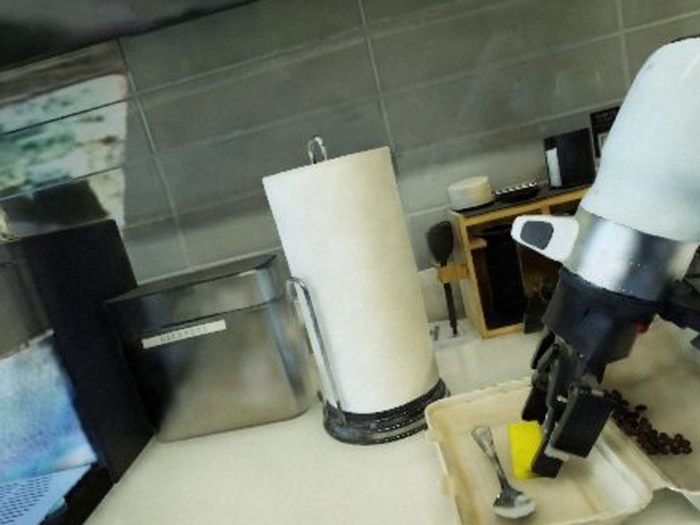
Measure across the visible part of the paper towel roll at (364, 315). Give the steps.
True size: about 27.9 cm
Opposite edges: (324, 160), (389, 408)
Size in the image = sqrt((389 - 324)^2 + (408 - 160)^2) = 256 px
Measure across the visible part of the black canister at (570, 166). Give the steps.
True size: about 8.1 cm
Opposite edges: (566, 133), (573, 187)
Size in the image = sqrt((573 - 566)^2 + (187 - 133)^2) = 54 px
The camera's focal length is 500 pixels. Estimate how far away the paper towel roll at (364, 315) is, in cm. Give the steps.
Distance from the camera = focal length * true size / size in the image = 500 * 27.9 / 256 = 54.5 cm
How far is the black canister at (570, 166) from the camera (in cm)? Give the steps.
Distance from the camera = focal length * true size / size in the image = 500 * 8.1 / 54 = 75.0 cm
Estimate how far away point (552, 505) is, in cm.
40.6
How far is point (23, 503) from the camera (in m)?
0.559
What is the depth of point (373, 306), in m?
0.538
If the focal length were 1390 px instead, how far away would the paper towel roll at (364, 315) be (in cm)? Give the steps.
Distance from the camera = focal length * true size / size in the image = 1390 * 27.9 / 256 = 151.5 cm
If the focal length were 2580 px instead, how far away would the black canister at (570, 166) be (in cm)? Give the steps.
Distance from the camera = focal length * true size / size in the image = 2580 * 8.1 / 54 = 387.0 cm
